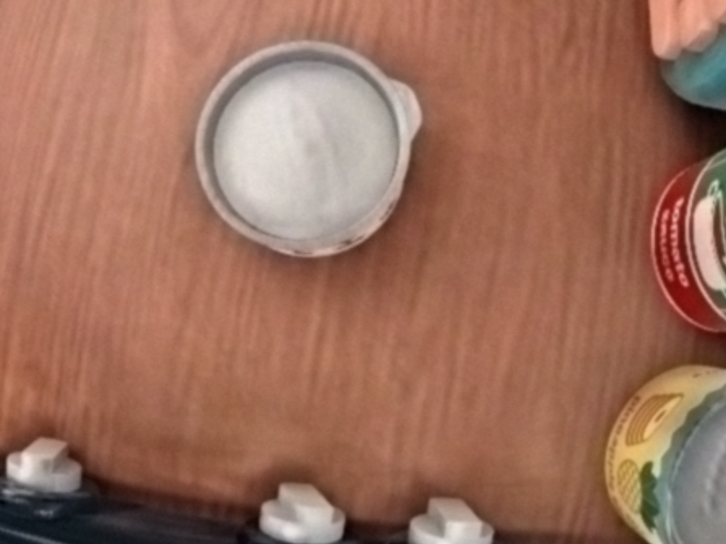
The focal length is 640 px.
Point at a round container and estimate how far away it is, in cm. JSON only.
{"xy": [323, 156], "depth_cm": 20.2}
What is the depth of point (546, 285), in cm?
21.1
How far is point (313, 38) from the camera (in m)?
0.234
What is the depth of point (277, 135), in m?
0.205
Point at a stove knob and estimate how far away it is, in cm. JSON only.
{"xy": [316, 517], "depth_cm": 17.9}
